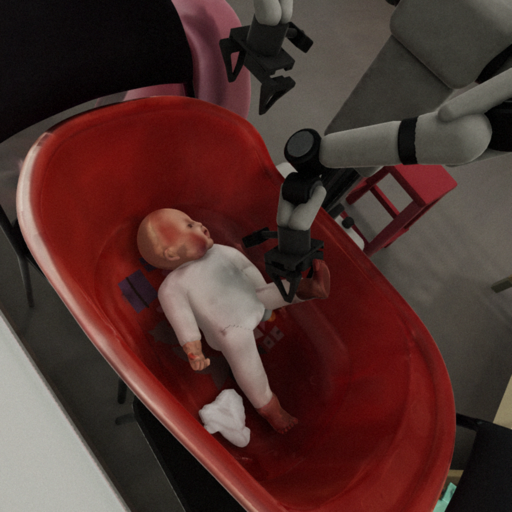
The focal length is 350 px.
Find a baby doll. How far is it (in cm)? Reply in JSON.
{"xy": [229, 301], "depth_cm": 65.5}
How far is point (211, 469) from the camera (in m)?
0.408
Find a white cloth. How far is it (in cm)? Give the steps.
Location: (224, 416)
Opposite edges: (204, 425), (245, 415)
Span in pixels = √((245 − 204)² + (425 − 415)²) = 42 px
Physical span ≈ 7.7 cm
Distance from the camera = focal length × physical span / span in pixels = 350 × 7.7 / 42 = 64.2 cm
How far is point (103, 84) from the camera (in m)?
0.618
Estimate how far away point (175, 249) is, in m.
0.657
